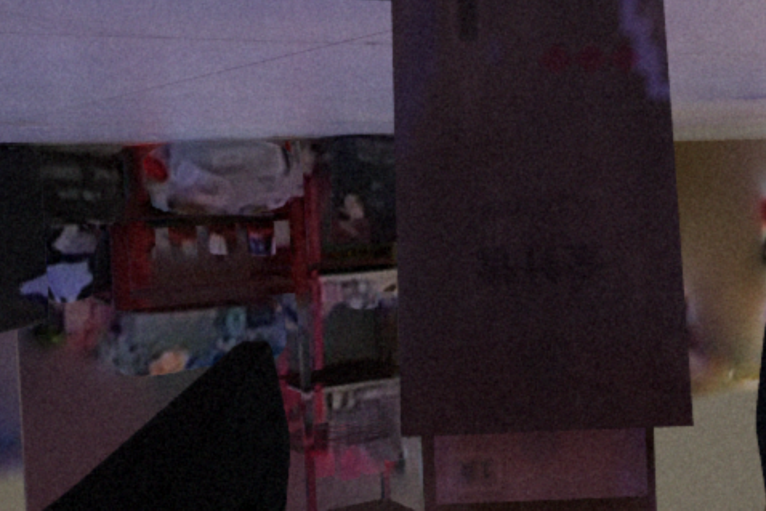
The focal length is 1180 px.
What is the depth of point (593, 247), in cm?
13.2
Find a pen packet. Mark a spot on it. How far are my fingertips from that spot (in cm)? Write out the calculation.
Where the fingertips would meet: pixel (518, 378), depth ≈ 11.6 cm
Pen packet: pixel (503, 316), depth ≈ 13.0 cm
Ahead = object depth − fingertip depth = 13.0 − 11.6 = 1.4 cm
Right of the fingertips ≈ -0.1 cm
Down from the fingertips ≈ -0.5 cm
Total distance = √(ahead² + right² + down²) = √(1.4² + (-0.1)² + (-0.5)²) = 1.5 cm
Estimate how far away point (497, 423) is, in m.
0.13
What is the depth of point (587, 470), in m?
0.17
